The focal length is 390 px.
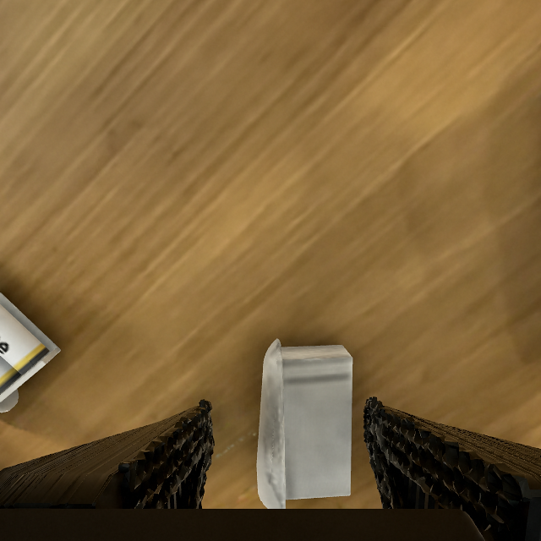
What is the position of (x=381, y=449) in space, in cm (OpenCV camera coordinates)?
(3.2, 5.2, 11.3)

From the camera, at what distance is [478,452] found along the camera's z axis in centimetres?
7.0

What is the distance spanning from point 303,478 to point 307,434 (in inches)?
0.62

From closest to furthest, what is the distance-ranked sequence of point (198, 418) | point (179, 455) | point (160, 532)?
point (160, 532), point (179, 455), point (198, 418)

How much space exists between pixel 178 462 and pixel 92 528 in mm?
42

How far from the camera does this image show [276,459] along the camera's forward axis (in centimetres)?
12.6

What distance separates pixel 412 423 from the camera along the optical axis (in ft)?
0.307

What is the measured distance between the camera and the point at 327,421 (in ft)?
0.426

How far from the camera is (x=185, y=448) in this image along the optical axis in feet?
0.311

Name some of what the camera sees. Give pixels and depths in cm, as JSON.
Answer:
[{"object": "white battery pack", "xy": [319, 405], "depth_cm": 12.9}]

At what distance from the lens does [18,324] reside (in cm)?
13.5

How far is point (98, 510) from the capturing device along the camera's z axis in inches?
2.02

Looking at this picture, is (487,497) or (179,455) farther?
(179,455)

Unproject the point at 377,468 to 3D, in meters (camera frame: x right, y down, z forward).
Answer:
(0.032, 0.060, 0.118)

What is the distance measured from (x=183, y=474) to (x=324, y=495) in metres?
0.064

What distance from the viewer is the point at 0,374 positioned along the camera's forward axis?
0.132m

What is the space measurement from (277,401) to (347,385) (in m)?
0.024

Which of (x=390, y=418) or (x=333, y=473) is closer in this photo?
(x=390, y=418)
